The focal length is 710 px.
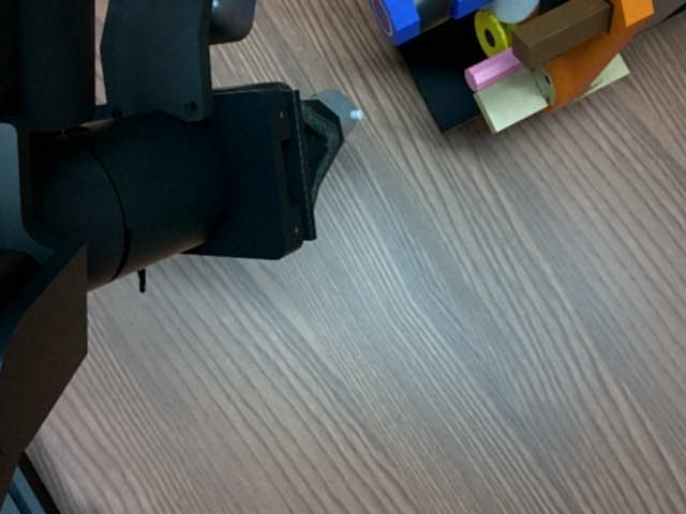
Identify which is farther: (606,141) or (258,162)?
(606,141)

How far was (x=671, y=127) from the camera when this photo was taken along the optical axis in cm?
50.4

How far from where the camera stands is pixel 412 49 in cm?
48.9

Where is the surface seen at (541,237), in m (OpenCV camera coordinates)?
(0.136, -0.014, 0.493)

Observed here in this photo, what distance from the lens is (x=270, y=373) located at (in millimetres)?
476

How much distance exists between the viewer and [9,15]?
0.173 metres

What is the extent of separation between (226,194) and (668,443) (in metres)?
0.370

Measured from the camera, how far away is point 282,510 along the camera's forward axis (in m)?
0.470

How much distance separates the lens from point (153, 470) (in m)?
0.466

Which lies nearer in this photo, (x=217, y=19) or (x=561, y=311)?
(x=217, y=19)

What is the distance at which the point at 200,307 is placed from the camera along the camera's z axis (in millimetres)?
476

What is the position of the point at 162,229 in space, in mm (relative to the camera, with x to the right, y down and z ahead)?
(-64, -10, 250)

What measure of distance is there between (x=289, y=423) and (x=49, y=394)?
0.312 metres

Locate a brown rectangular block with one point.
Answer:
[579, 21]

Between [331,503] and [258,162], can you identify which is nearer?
[258,162]

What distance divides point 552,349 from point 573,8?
24.1cm

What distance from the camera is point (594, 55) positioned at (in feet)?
1.167

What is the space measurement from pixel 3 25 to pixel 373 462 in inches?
14.76
